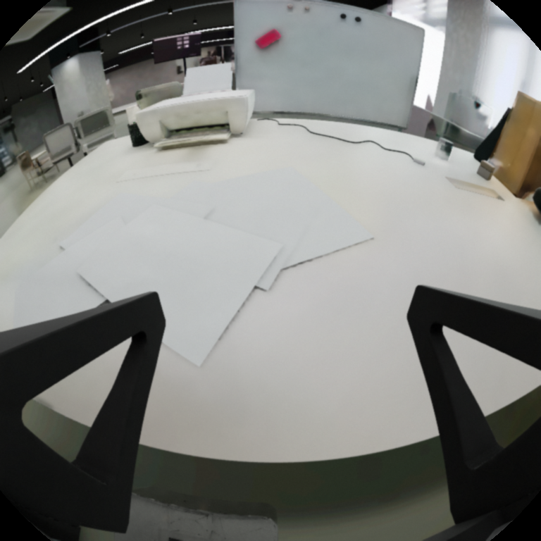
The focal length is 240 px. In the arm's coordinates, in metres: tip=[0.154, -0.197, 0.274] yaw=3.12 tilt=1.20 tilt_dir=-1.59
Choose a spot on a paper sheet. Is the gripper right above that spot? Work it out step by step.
Paper sheet: at (210, 272)
Going straight down, the gripper lands at: (277, 404)
Gap right in the image ≈ -0.090 m
Gap up in the image ≈ 0.169 m
Image right, in the arm's axes = (cos(yaw), sin(yaw)) = (cos(3.12), sin(3.12)) = (-1.000, 0.022)
Image up, in the arm's axes = (-sin(yaw), cos(yaw)) = (-0.022, -1.000)
Move = gap right × image right + gap up × image up = -0.090 × (-1.000, 0.022) + 0.169 × (-0.022, -1.000) = (0.086, -0.171) m
Target = tip + move = (0.154, -0.197) + (0.086, -0.171) = (0.240, -0.368) m
Length of the move = √(0.086² + (-0.171)²) = 0.191 m
Lined up (within 0.02 m)? 0.191 ≥ 0.02, so no
